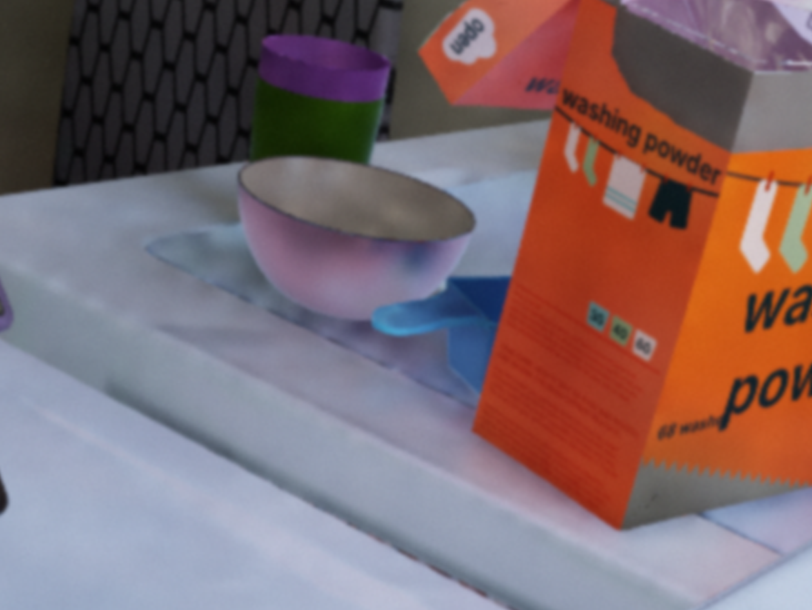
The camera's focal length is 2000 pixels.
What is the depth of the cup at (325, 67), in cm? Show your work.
Physical size ≈ 6.9 cm
Edges: (260, 57), (386, 78)
Size in pixels = √((386 - 260)² + (78 - 57)²) = 128 px
Depth = focal length × physical size / size in pixels = 2000 × 6.9 / 128 = 107.8 cm
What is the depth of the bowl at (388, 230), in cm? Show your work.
Physical size ≈ 11.0 cm
Edges: (240, 218), (457, 262)
Size in pixels = √((457 - 240)² + (262 - 218)²) = 221 px
Depth = focal length × physical size / size in pixels = 2000 × 11.0 / 221 = 99.5 cm
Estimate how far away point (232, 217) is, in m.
1.147
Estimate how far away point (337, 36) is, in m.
1.715
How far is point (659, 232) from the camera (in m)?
0.845
